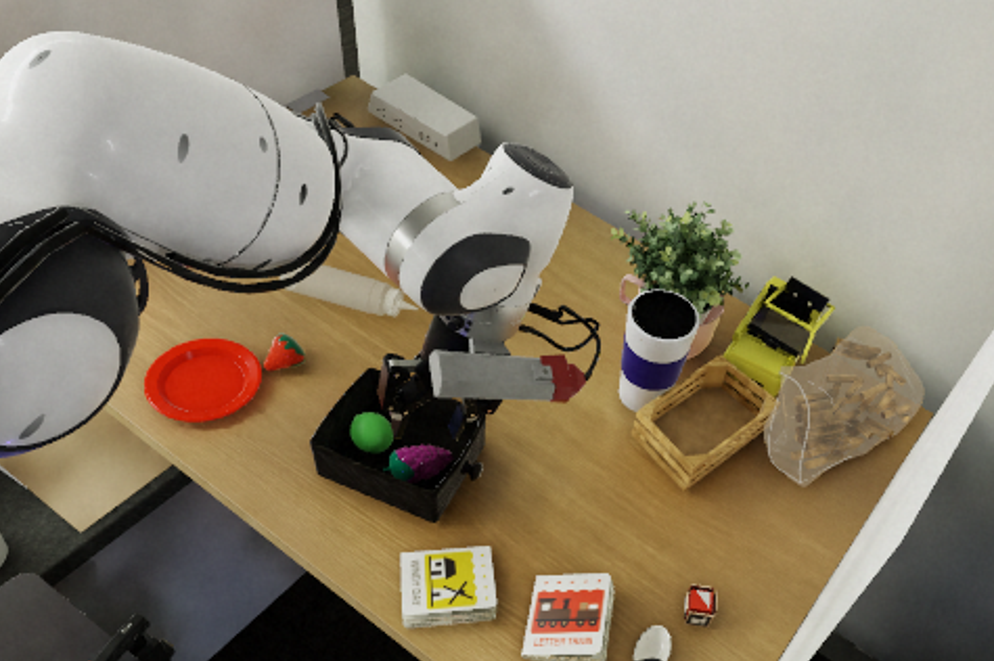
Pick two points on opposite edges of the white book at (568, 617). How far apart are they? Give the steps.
Actual size ~ 9.4 cm
Opposite edges: (529, 613), (610, 623)
Size in pixels = sqrt((610 - 529)**2 + (623 - 613)**2) = 82 px
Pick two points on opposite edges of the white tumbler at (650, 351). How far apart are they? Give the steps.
Actual size ~ 8.0 cm
Opposite edges: (623, 348), (685, 357)
Size in pixels = sqrt((685 - 623)**2 + (357 - 348)**2) = 63 px
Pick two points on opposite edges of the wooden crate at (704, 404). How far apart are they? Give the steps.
Actual size ~ 12.0 cm
Opposite edges: (678, 384), (732, 454)
Size in pixels = sqrt((732 - 678)**2 + (454 - 384)**2) = 88 px
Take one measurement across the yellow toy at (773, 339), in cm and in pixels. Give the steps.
Actual size ~ 15.5 cm
Opposite edges: (749, 377), (807, 286)
Size in pixels = sqrt((807 - 749)**2 + (377 - 286)**2) = 108 px
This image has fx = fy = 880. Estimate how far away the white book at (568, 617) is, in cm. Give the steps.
Distance = focal length * actual size / size in pixels = 880 * 9.4 / 82 = 100.9 cm
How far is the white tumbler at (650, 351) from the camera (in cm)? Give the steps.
Distance = focal length * actual size / size in pixels = 880 * 8.0 / 63 = 111.7 cm
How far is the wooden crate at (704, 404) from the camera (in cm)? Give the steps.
Distance = focal length * actual size / size in pixels = 880 * 12.0 / 88 = 120.0 cm
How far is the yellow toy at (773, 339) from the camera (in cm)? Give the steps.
Distance = focal length * actual size / size in pixels = 880 * 15.5 / 108 = 126.3 cm
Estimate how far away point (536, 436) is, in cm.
116.3
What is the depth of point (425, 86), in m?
1.521
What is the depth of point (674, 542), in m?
1.095
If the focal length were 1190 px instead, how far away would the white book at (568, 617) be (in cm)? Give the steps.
Distance = focal length * actual size / size in pixels = 1190 * 9.4 / 82 = 136.4 cm
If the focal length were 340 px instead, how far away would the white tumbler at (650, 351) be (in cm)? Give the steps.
Distance = focal length * actual size / size in pixels = 340 * 8.0 / 63 = 43.2 cm
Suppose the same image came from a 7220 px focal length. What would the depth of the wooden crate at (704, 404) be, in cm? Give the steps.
Distance = focal length * actual size / size in pixels = 7220 * 12.0 / 88 = 984.5 cm
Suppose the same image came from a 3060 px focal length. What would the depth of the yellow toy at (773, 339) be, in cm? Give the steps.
Distance = focal length * actual size / size in pixels = 3060 * 15.5 / 108 = 439.2 cm
